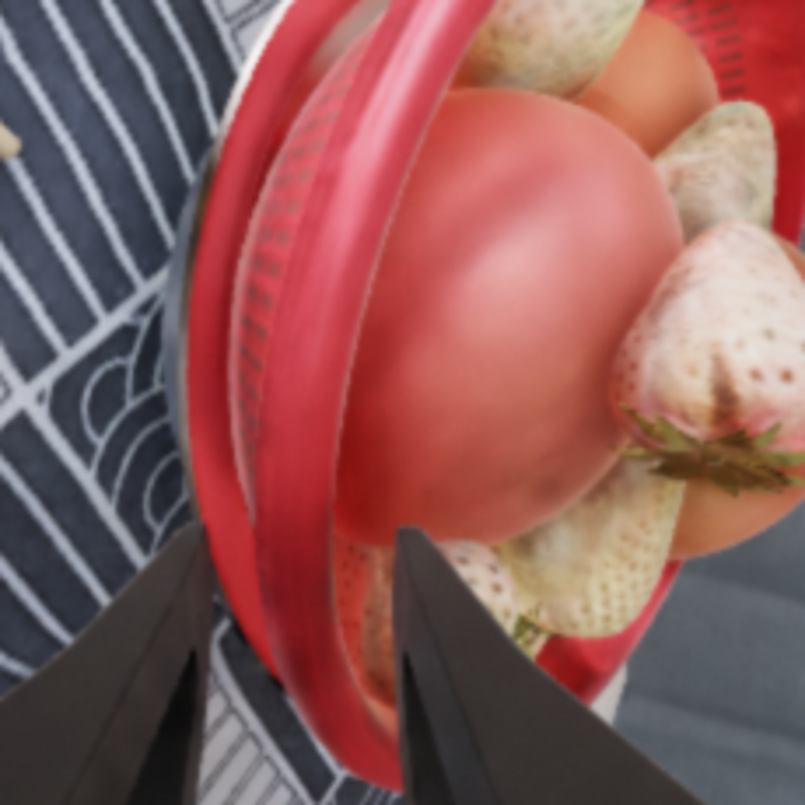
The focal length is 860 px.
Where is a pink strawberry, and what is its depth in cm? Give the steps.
Location: (691, 386)
Opposite edges: (689, 479), (804, 281)
Apparent span = sqrt((804 - 689)^2 + (479 - 281)^2) = 229 px
Physical span: about 3.2 cm
Distance = focal length * physical span / apparent span = 860 * 3.2 / 229 = 12.0 cm
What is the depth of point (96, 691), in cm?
6.6
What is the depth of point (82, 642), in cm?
7.4
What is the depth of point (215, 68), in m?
0.18
